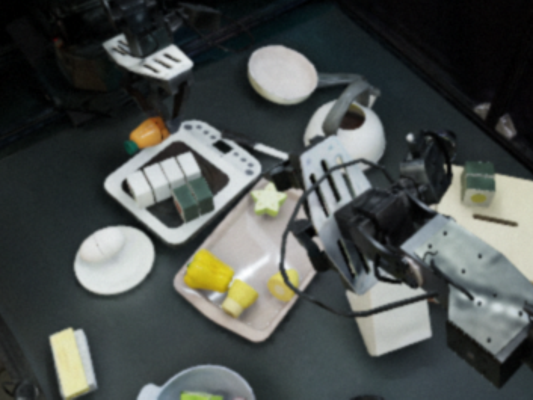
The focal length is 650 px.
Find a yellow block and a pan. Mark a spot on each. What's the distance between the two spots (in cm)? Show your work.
Yellow block: at (64, 347), depth ≈ 76.5 cm
Pan: at (296, 76), depth ≈ 110.9 cm
Offset in the image plane ≈ 42.3 cm
Depth offset = 110.9 − 76.5 = 34.4 cm
Distance = √(offset in the image plane² + depth offset²) = √(42.3² + 34.4²) = 54.5 cm
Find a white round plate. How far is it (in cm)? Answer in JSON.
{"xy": [107, 278], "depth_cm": 85.3}
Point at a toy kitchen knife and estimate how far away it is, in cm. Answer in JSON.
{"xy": [252, 144], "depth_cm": 98.8}
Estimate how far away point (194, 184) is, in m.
0.87
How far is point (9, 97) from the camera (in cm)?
103.4
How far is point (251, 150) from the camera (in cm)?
100.8
